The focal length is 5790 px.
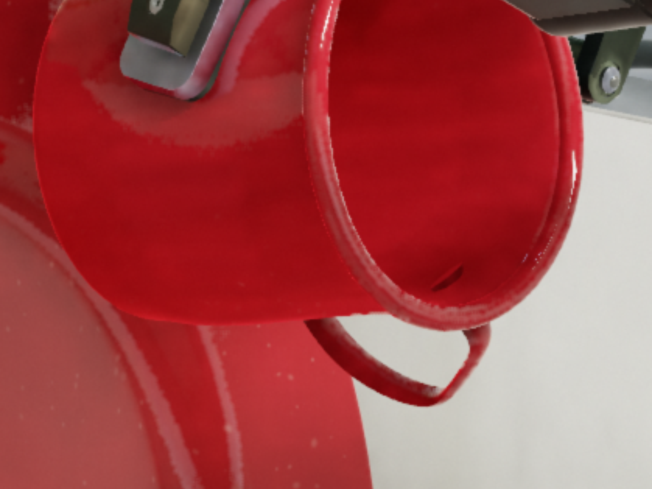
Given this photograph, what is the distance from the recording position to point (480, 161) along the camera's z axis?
1218 mm

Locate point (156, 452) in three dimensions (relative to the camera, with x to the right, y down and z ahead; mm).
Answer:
(-38, 47, 1297)

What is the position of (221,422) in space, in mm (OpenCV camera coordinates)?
(-23, 40, 1299)

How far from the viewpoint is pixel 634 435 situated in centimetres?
145.9

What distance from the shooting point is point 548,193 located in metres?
1.205

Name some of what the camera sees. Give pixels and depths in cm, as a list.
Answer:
- red mug (453,98): 122.3 cm

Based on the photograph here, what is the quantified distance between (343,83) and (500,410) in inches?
7.79

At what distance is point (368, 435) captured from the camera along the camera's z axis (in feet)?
4.527

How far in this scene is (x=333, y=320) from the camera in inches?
48.17

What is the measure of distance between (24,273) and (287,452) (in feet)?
0.263

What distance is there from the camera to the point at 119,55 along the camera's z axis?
1181 millimetres

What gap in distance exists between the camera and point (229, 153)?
1161 millimetres

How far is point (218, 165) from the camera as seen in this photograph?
3.816 ft
